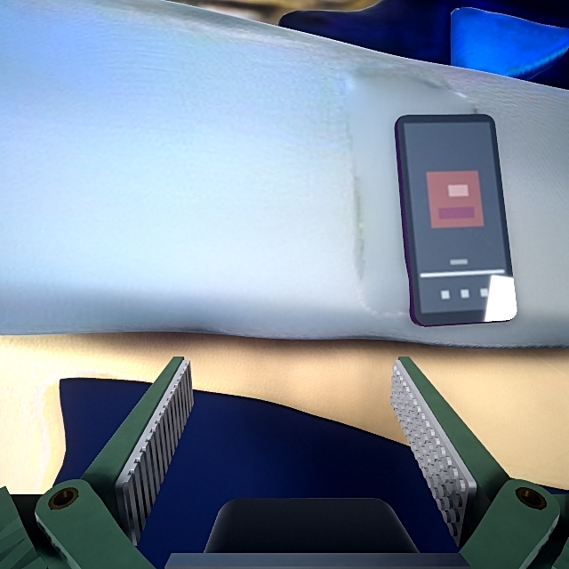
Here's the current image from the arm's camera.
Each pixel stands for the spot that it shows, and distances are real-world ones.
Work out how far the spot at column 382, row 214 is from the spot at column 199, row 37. Roughly 18.7 cm
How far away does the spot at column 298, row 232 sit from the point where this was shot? Roughly 25.2 cm
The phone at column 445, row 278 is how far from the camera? Roughly 25.1 cm
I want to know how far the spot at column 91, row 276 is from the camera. Roughly 24.5 cm
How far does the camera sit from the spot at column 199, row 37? Roughly 27.1 cm
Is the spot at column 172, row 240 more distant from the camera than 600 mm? No
